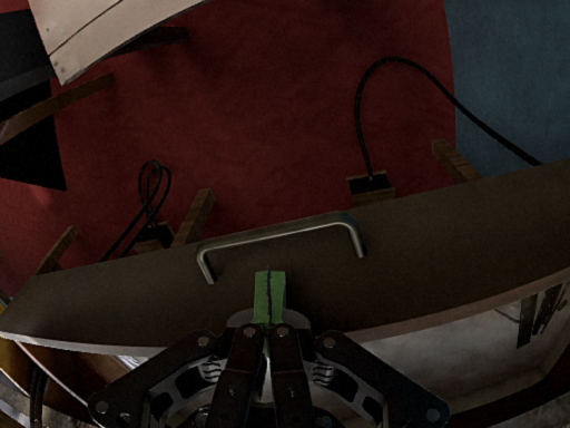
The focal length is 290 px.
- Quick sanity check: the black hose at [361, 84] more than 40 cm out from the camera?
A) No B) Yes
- B) Yes
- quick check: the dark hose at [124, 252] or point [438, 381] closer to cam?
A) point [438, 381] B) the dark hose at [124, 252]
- A) point [438, 381]
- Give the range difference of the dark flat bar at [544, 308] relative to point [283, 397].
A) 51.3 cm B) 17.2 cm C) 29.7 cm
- B) 17.2 cm
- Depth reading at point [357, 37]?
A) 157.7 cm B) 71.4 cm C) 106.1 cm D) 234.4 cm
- B) 71.4 cm
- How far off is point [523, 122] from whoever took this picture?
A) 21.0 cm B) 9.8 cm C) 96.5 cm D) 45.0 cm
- D) 45.0 cm
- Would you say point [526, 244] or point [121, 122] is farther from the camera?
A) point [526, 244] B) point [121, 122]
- B) point [121, 122]
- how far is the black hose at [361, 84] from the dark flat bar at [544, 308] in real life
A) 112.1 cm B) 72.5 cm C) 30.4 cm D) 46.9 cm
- B) 72.5 cm
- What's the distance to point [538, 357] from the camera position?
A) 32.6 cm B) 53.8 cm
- A) 32.6 cm
